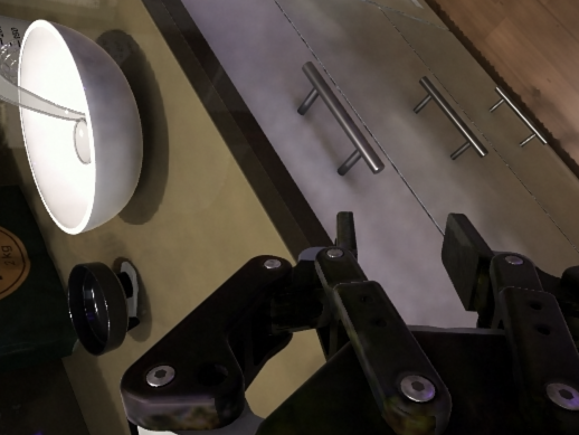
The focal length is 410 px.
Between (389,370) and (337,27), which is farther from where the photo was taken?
(337,27)

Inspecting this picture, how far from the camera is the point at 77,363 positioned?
2.120ft

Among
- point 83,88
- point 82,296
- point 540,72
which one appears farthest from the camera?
point 540,72

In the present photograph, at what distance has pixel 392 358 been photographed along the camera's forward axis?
0.077 meters

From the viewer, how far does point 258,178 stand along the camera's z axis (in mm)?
284

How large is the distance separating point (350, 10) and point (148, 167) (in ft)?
1.443

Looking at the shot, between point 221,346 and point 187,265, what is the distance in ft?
0.902

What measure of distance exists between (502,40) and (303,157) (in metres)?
0.870

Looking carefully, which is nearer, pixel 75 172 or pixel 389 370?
pixel 389 370

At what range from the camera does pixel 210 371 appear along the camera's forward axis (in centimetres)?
8.4

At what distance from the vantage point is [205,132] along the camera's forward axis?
0.302 metres

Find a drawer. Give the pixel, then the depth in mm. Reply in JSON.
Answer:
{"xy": [419, 109], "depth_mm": 538}

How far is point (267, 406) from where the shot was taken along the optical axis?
30.4 cm

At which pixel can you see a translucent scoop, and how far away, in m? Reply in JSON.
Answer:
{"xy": [11, 91], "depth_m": 0.329}

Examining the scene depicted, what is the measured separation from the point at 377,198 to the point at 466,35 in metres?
0.861

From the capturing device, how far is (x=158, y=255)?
0.388 m

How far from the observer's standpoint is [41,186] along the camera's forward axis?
41.1cm

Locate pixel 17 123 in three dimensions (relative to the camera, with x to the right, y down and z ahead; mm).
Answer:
(-409, -141, 641)

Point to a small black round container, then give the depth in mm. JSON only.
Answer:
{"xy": [114, 315], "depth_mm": 391}

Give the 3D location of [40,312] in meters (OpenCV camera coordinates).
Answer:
(-0.344, 0.132, 0.583)
